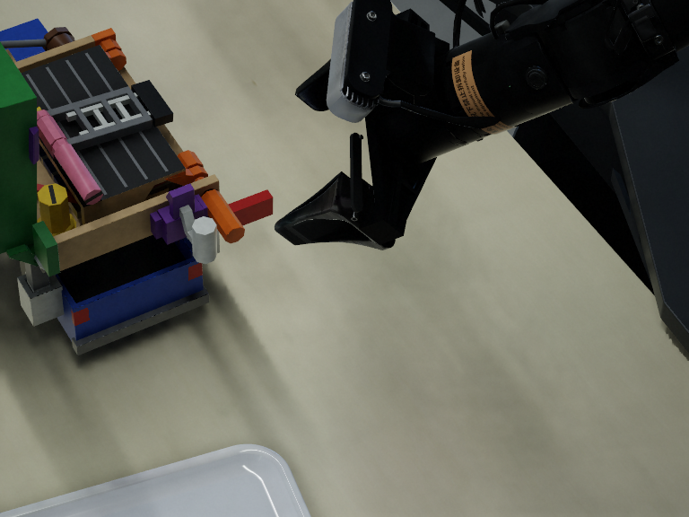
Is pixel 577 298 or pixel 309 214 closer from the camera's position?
pixel 309 214

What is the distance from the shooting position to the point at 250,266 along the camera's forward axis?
5.639 ft

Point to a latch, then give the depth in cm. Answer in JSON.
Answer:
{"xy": [200, 232], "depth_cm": 153.1}

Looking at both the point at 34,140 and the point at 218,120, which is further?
the point at 218,120

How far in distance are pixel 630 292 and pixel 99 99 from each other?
409mm

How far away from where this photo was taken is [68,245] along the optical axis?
1.550 m

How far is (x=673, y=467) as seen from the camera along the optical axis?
1.607 meters

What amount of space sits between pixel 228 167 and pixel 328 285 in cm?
13.9

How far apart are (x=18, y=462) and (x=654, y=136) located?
0.533m

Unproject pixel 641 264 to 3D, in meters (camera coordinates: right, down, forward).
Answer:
(0.259, 0.005, 2.063)

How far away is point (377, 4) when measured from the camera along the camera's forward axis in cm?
140.1

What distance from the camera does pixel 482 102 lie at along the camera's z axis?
139.0 centimetres

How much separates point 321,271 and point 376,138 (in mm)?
306

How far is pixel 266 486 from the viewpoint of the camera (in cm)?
158.5

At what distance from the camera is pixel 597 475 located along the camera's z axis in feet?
5.254

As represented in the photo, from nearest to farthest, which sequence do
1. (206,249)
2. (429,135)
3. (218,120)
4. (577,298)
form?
(429,135)
(206,249)
(577,298)
(218,120)

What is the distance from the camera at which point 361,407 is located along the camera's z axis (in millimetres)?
1636

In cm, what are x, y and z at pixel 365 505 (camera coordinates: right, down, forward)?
(1.4, 16.5, 158.2)
